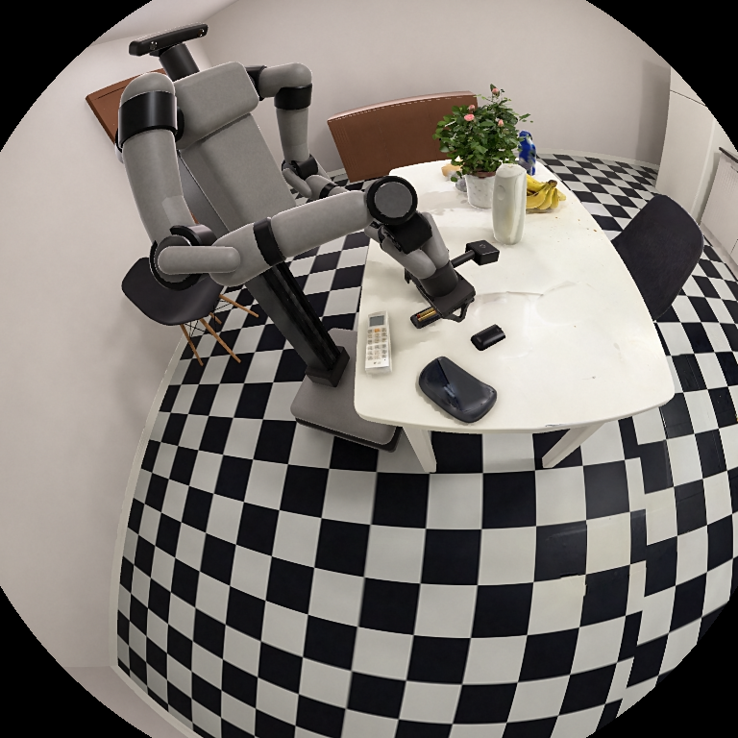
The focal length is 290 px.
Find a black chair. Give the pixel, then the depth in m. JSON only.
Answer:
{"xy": [201, 302], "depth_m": 1.485}

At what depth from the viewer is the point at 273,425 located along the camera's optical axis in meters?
1.450

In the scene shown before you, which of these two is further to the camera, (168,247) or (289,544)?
(289,544)

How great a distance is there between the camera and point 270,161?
0.515 m

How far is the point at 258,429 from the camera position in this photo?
146.3cm

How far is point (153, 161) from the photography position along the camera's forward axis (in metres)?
0.233

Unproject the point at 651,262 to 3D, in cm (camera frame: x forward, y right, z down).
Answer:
(65.8, 101.3, -38.0)

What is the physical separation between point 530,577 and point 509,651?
317 mm

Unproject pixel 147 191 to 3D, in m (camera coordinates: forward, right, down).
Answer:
(0.248, -0.278, -0.222)

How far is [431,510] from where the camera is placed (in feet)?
3.407

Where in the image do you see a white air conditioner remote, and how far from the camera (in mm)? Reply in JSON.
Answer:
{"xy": [379, 365], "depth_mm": 532}

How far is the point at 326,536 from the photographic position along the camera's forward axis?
1.086 m

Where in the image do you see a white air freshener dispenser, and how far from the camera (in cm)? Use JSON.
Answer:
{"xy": [504, 184], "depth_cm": 51.0}

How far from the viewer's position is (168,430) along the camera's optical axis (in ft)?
5.433

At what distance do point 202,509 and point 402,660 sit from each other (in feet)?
4.005

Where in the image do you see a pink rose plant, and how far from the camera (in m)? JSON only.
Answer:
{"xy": [491, 135], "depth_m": 0.548}

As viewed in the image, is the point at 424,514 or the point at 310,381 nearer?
the point at 424,514

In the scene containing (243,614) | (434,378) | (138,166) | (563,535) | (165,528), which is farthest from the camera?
(165,528)

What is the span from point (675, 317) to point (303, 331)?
6.729 feet

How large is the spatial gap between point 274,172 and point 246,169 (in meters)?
0.084

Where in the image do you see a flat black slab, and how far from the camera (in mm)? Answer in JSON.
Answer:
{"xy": [471, 402], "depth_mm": 452}

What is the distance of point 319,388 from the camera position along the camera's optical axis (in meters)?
1.234

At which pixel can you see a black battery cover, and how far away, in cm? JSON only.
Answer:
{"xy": [479, 343], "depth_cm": 50.9}
